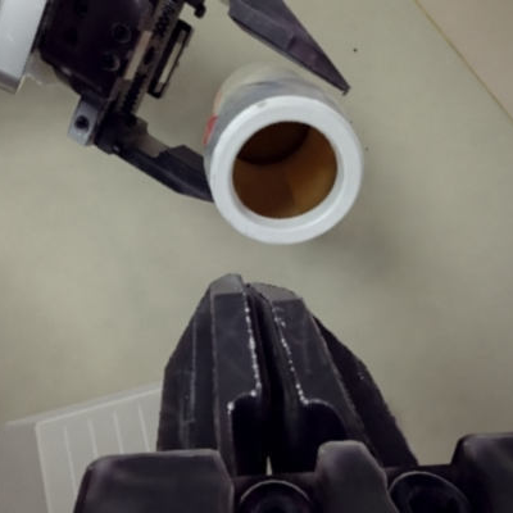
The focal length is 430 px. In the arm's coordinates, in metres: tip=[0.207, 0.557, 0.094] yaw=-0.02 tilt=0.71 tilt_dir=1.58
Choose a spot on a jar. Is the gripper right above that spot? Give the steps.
Jar: at (299, 163)
Going straight down, the gripper lands at: (232, 328)
Error right in the picture ≈ 0.035 m
Error up in the picture ≈ 0.074 m
Picture right, in the arm's axes = (cos(yaw), sin(yaw)) = (cos(-0.02), sin(-0.02)) = (1.000, -0.020)
Picture up, in the arm's axes = (-sin(yaw), cos(yaw)) = (0.020, 1.000)
Move = error right · picture right + error up · picture up = 0.035 · (1.000, -0.020) + 0.074 · (0.020, 1.000) = (0.036, 0.073) m
Target = tip + move = (0.207, 0.557) + (0.036, 0.073) = (0.243, 0.630) m
Length of the move = √(0.036² + 0.073²) = 0.081 m
Lined up (within 0.02 m)? 0.081 ≥ 0.02, so no
